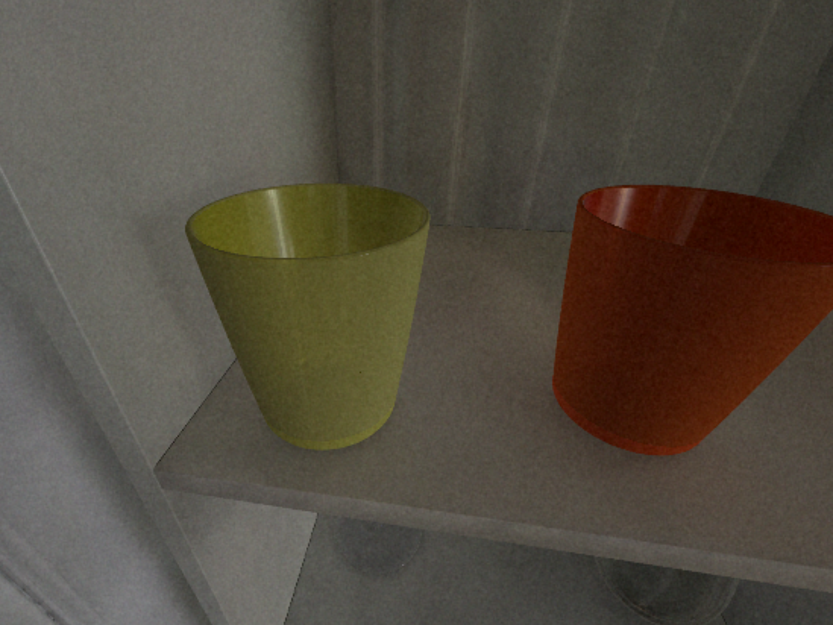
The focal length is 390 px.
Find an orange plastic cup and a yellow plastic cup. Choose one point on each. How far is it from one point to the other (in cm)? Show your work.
Orange plastic cup: at (688, 322), depth ≈ 10.8 cm
Yellow plastic cup: at (310, 364), depth ≈ 11.5 cm
Offset across the image ≈ 10.8 cm
Depth offset = 11.5 − 10.8 = 0.7 cm
Straight-line distance = √(offset across the image² + depth offset²) = √(10.8² + 0.7²) = 10.8 cm
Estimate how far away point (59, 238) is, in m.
0.100
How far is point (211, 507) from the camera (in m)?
0.185
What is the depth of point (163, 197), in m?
0.136
